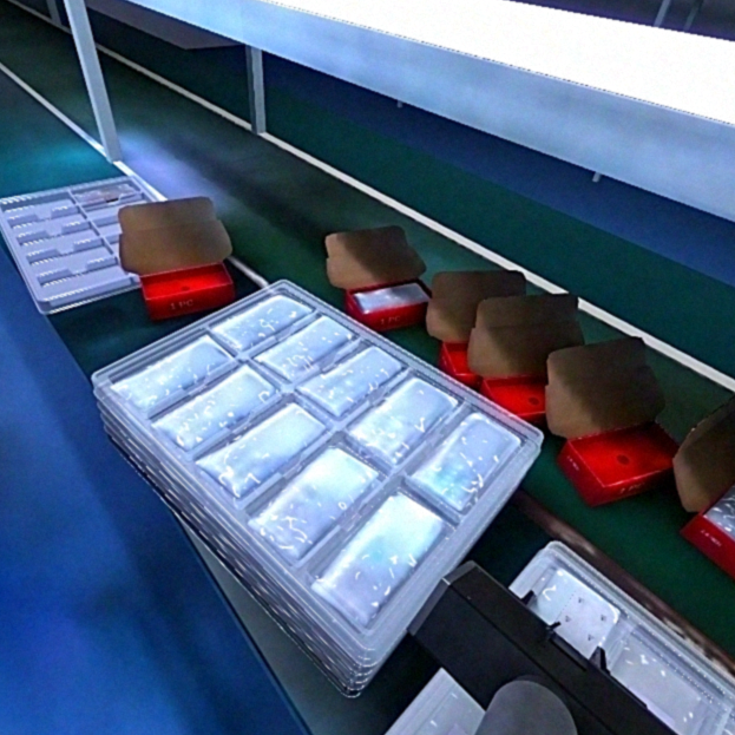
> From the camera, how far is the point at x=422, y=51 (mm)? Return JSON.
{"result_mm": 464}
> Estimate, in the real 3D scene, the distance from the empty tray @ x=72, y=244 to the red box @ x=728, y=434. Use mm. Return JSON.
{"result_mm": 1086}
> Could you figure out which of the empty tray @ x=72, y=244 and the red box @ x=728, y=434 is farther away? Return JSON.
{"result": "empty tray"}
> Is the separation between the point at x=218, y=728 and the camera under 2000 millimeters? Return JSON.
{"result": true}
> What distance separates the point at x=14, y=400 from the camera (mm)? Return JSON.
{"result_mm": 1513}
